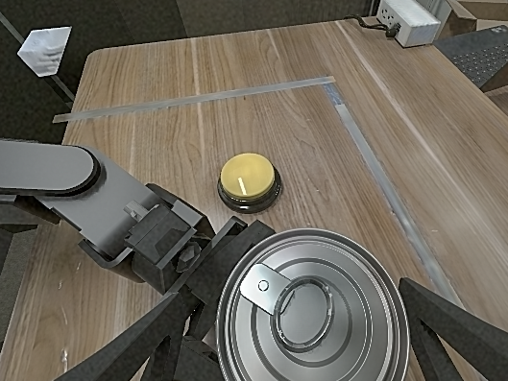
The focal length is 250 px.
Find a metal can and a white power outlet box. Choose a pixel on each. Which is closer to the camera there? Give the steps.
Metal can: pixel (290, 376), depth ≈ 8.1 cm
White power outlet box: pixel (423, 24), depth ≈ 51.7 cm
Comparison: 8.1 < 51.7
Closer: metal can
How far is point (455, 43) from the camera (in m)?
0.678
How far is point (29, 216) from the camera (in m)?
0.215
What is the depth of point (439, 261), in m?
0.304
